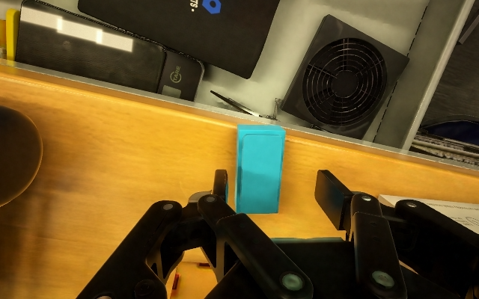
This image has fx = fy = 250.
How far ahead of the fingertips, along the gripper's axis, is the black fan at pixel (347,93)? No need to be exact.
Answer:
approximately 7 inches
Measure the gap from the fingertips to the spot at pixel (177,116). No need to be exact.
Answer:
approximately 3 inches
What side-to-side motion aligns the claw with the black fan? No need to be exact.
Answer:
right by 5 inches
